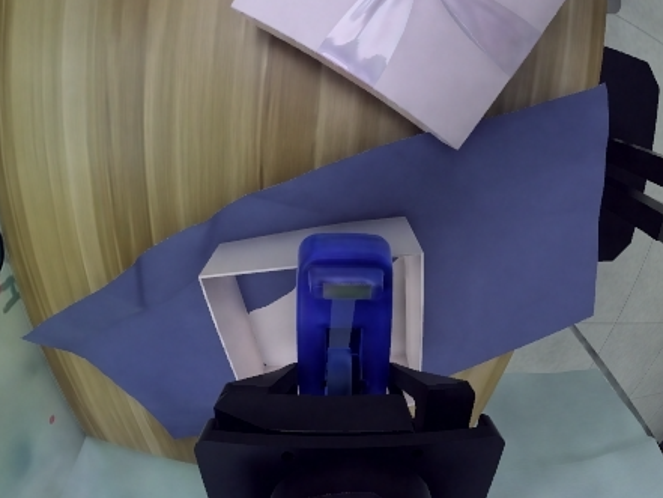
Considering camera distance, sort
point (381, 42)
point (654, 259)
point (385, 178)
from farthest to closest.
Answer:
point (654, 259) > point (385, 178) > point (381, 42)

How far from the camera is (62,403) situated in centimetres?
40.2

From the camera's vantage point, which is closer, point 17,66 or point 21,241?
point 17,66

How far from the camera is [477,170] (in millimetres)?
243

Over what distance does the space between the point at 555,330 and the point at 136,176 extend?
0.449 m

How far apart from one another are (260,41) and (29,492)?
606 mm

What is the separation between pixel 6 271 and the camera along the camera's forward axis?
302 mm

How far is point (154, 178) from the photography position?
271 mm

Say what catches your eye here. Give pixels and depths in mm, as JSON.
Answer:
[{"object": "tape roll", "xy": [349, 366], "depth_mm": 179}]

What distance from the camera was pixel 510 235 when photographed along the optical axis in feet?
0.931

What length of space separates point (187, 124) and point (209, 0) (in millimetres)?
99

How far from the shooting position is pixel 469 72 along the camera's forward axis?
0.176 metres

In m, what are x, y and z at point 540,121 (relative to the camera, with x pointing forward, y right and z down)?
(0.207, 0.144, -0.089)

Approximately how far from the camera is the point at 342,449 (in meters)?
0.095

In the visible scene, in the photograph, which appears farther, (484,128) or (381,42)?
(484,128)

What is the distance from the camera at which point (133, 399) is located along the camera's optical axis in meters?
0.397

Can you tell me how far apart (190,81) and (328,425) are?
0.823 ft

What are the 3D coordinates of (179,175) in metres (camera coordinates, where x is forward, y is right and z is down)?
(0.271, -0.124, -0.061)
